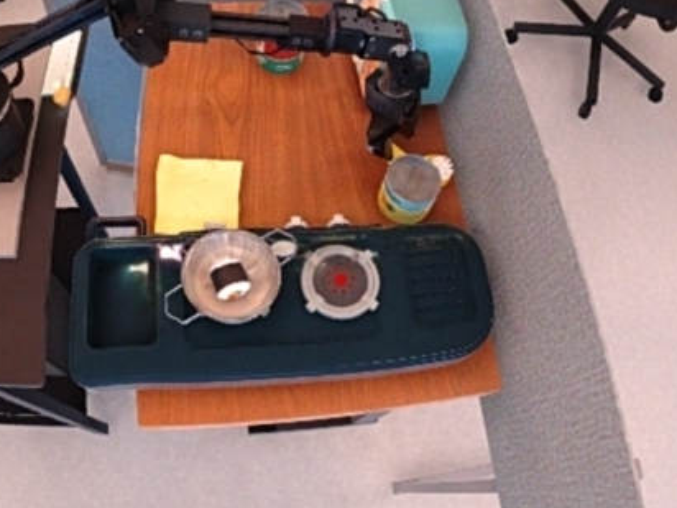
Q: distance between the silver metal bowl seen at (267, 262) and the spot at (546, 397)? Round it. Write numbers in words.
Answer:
thirty-one centimetres
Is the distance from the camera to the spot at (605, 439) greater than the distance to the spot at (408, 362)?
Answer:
no
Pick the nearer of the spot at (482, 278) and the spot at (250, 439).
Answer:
the spot at (482, 278)
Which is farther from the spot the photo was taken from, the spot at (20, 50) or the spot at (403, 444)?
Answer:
the spot at (403, 444)
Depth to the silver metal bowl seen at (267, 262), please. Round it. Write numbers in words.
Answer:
fifty-nine centimetres
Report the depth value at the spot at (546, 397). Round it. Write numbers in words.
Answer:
fifty-five centimetres
